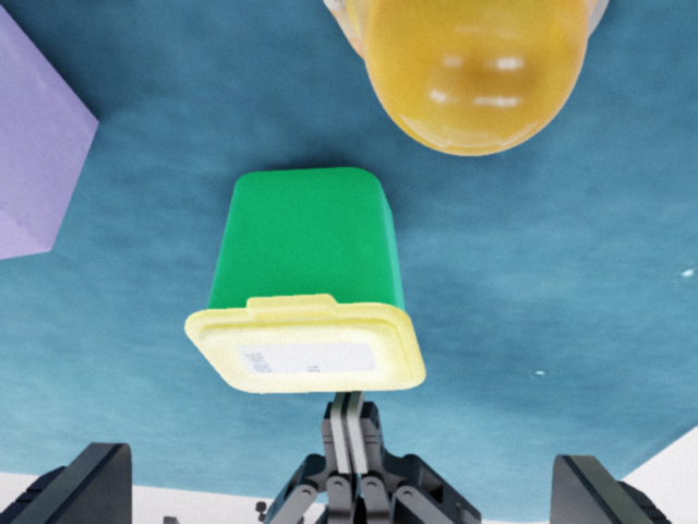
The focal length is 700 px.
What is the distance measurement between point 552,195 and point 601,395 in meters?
0.225

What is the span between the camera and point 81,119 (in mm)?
281

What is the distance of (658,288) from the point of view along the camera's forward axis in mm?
368

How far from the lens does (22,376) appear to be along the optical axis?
0.521 metres

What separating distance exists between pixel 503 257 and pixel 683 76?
5.00 inches

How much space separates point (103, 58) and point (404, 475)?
0.792 ft

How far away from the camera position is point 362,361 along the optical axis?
28.3 centimetres

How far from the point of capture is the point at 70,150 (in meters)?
0.273

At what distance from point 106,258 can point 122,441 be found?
308 mm

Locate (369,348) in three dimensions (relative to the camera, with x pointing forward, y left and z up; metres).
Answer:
(0.273, -0.008, -0.034)

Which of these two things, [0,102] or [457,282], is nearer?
[0,102]

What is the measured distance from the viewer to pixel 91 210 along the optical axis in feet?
1.130

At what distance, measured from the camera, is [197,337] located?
27.6cm

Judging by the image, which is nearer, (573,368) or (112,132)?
(112,132)

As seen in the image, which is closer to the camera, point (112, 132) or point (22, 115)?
point (22, 115)

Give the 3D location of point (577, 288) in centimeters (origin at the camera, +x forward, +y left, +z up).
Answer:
(37.4, -12.2, -1.4)

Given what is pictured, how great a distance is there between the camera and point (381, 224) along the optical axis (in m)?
0.292

